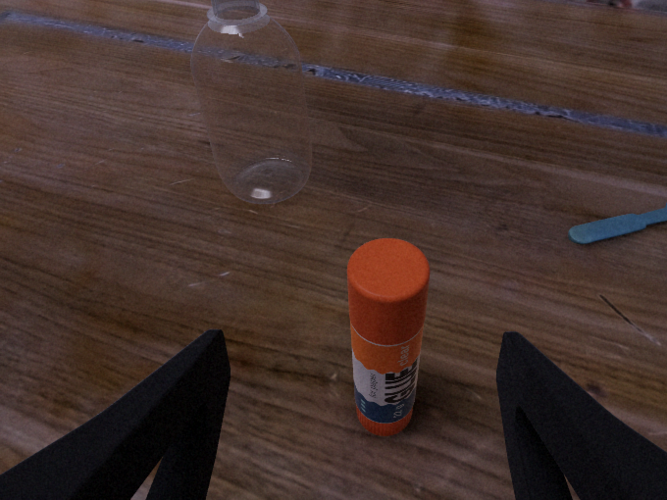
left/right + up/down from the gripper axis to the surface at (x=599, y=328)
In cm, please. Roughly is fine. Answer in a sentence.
In the tool frame, pointing the fingers straight at the surface at (x=599, y=328) calls for a shift of 12 cm right and 10 cm down.
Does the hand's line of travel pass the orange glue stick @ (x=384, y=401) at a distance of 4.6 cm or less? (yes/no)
no
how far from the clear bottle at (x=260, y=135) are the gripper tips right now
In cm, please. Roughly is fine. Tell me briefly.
21 cm, roughly.
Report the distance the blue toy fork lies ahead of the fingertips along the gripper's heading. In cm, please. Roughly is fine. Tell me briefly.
Estimated 19 cm.
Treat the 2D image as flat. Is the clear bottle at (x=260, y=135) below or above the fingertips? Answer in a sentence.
In the 2D image, the clear bottle at (x=260, y=135) is above the fingertips.
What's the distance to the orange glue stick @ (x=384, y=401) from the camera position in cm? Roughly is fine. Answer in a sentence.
That's 20 cm.
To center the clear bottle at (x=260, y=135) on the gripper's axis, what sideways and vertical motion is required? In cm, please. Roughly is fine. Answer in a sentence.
The gripper should go 6 cm left and 3 cm down.
